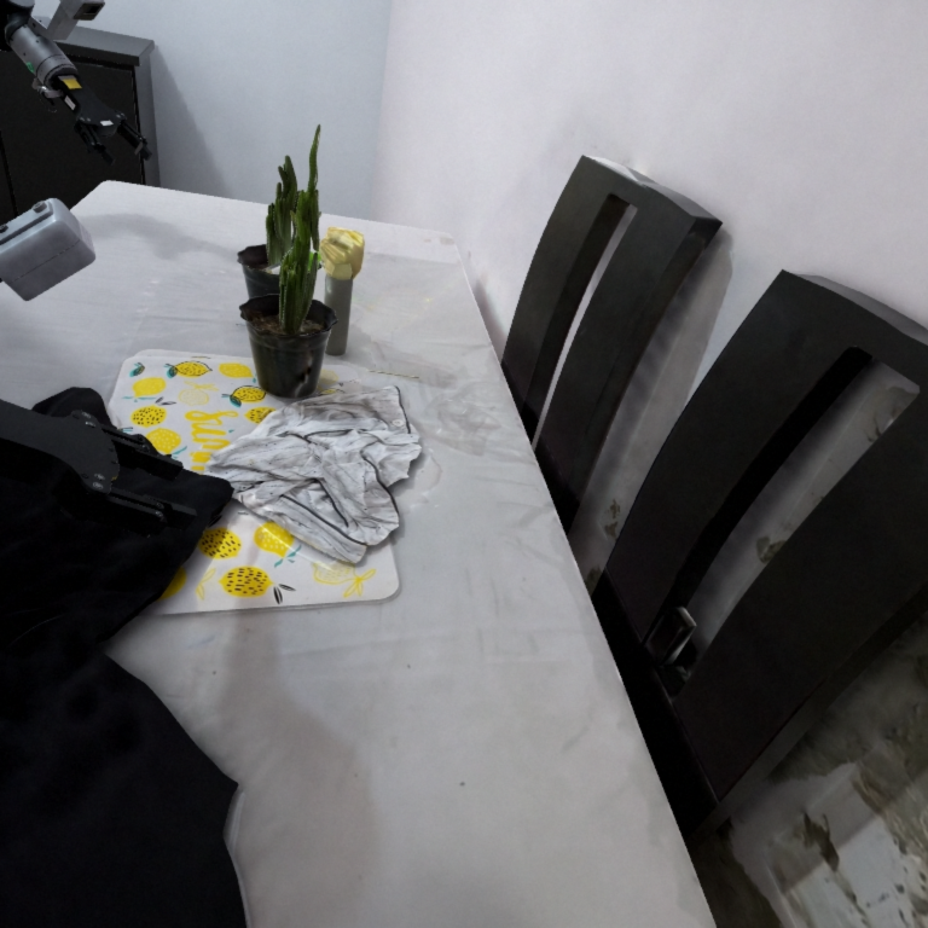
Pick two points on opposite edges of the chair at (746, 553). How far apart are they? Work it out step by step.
True size ~ 30.6 cm
Edge pixels: (640, 487), (891, 643)
Apparent size = sqrt((891 - 640)**2 + (643 - 487)**2) = 296 px
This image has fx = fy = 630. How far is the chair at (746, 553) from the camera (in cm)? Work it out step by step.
Depth = focal length * true size / apparent size = 630 * 30.6 / 296 = 65.1 cm
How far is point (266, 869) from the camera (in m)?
0.40
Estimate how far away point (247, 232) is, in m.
1.27
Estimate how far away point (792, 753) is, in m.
0.68
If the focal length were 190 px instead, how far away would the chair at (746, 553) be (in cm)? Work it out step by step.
Depth = focal length * true size / apparent size = 190 * 30.6 / 296 = 19.6 cm
